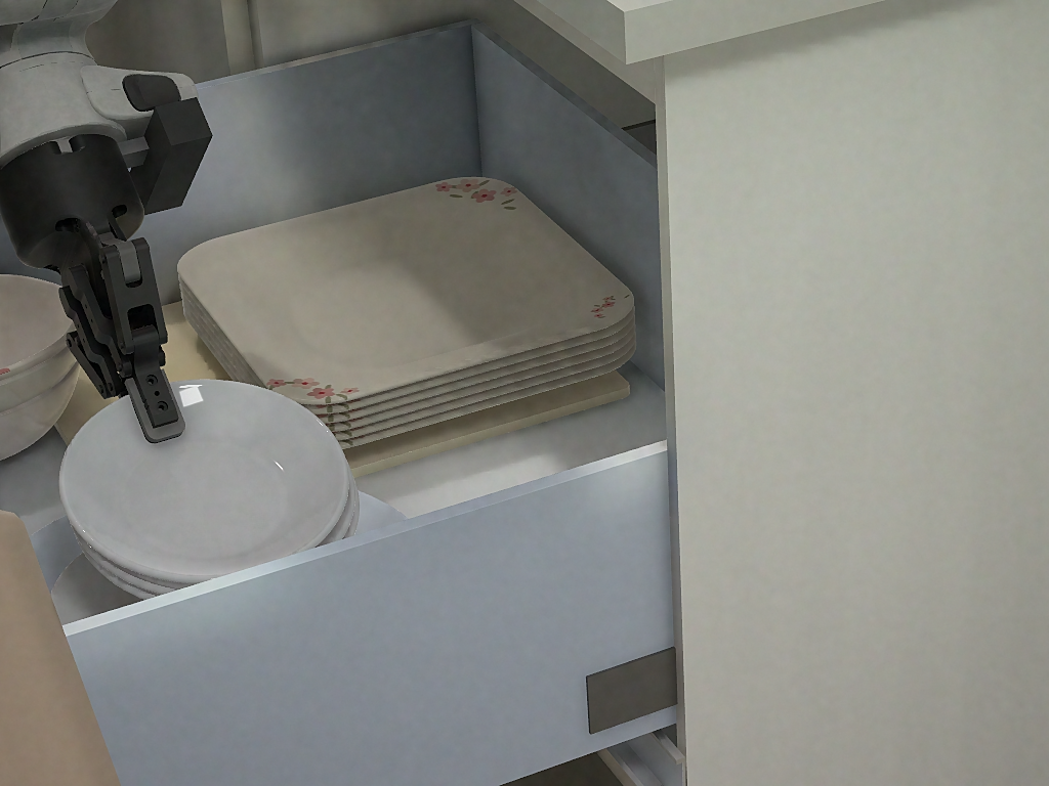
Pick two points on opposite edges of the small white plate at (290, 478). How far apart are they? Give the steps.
Actual size ≈ 15.1 cm
Opposite edges: (68, 518), (334, 436)
Apparent size = √((334 − 68)² + (518 − 436)²) = 278 px
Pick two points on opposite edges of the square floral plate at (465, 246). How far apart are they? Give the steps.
Actual size ≈ 23.8 cm
Opposite edges: (225, 333), (578, 244)
Apparent size = √((578 − 225)² + (333 − 244)²) = 364 px
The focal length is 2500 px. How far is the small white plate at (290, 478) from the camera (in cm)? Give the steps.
Depth = focal length × actual size ÷ apparent size = 2500 × 15.1 ÷ 278 = 135.8 cm
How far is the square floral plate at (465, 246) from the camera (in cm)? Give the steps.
Depth = focal length × actual size ÷ apparent size = 2500 × 23.8 ÷ 364 = 163.5 cm
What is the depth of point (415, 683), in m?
1.211
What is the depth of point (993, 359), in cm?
127.0
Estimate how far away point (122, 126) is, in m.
1.401
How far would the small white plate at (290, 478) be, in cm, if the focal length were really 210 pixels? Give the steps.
Depth = focal length × actual size ÷ apparent size = 210 × 15.1 ÷ 278 = 11.4 cm
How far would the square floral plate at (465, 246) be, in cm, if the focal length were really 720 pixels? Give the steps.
Depth = focal length × actual size ÷ apparent size = 720 × 23.8 ÷ 364 = 47.1 cm
